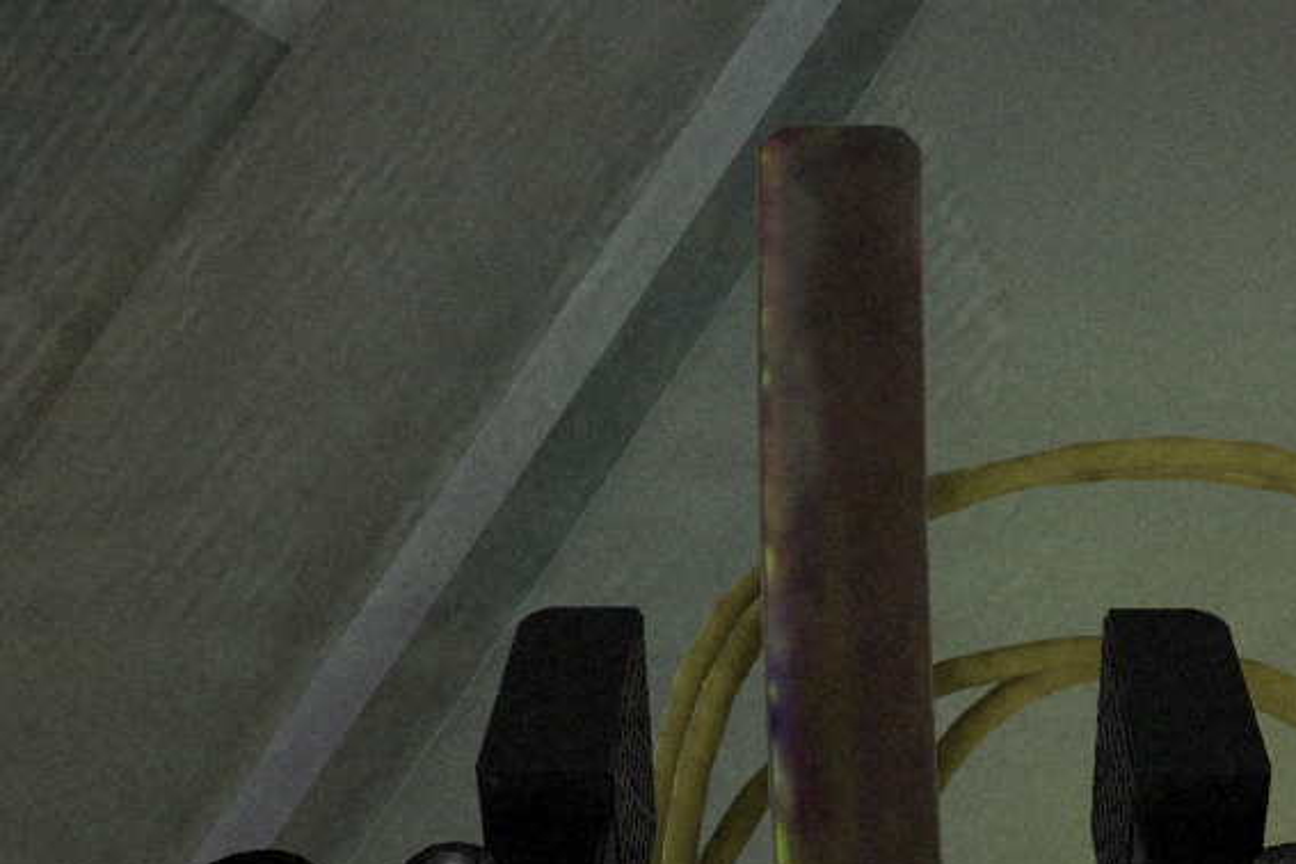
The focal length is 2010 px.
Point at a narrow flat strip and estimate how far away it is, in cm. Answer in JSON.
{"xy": [817, 394], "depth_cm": 15.4}
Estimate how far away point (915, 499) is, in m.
0.15
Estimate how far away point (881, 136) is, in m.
0.15
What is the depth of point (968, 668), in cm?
16.2
